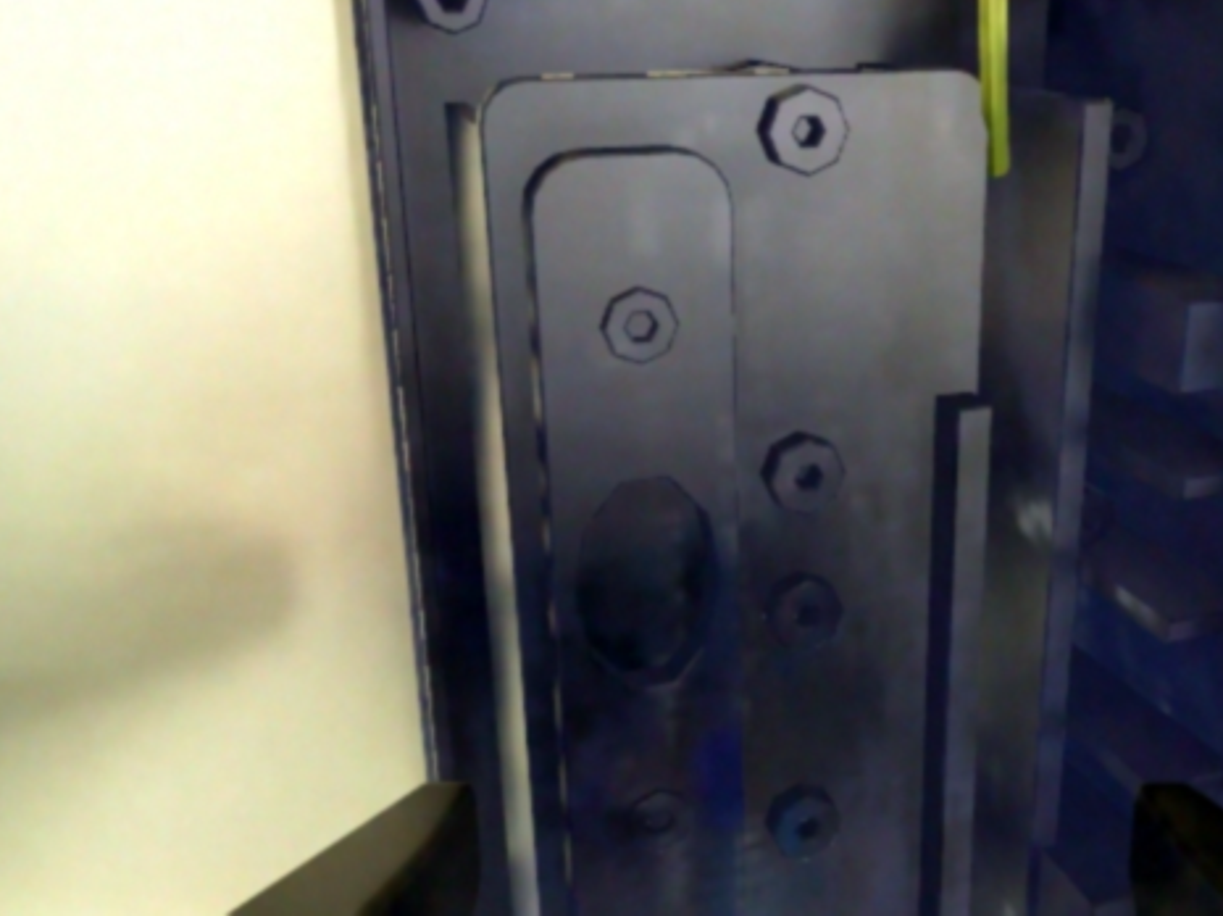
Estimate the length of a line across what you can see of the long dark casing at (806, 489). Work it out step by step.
Physical size ≈ 5.1 cm
Opposite edges: (479, 493), (988, 488)
Apparent size = √((988 − 479)² + (493 − 488)²) = 509 px
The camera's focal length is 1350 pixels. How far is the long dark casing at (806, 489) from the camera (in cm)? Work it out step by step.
Depth = focal length × physical size ÷ apparent size = 1350 × 5.1 ÷ 509 = 13.5 cm
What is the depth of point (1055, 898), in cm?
15.4
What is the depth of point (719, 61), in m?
0.146
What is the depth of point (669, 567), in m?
0.132
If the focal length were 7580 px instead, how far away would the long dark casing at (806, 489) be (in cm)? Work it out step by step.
Depth = focal length × physical size ÷ apparent size = 7580 × 5.1 ÷ 509 = 75.9 cm
